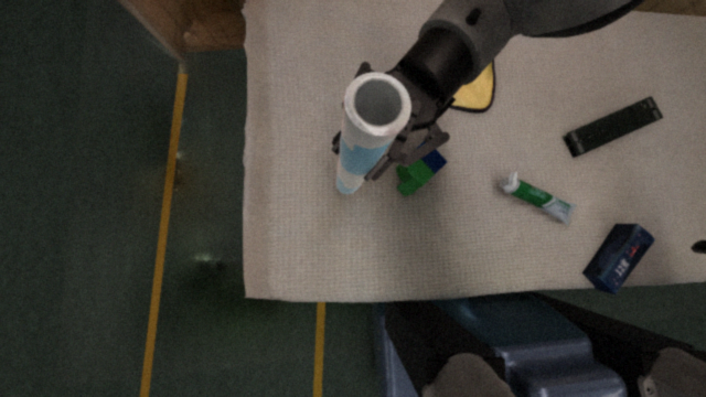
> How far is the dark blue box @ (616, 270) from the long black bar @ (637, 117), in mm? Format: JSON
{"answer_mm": 395}
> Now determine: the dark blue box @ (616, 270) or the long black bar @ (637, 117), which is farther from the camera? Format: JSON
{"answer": "long black bar"}
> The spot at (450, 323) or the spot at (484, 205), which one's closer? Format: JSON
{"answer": "spot at (484, 205)"}
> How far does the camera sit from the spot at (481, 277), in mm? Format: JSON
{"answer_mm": 483}
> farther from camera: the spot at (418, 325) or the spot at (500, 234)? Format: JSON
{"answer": "spot at (418, 325)"}
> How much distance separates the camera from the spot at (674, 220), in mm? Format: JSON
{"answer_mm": 549}
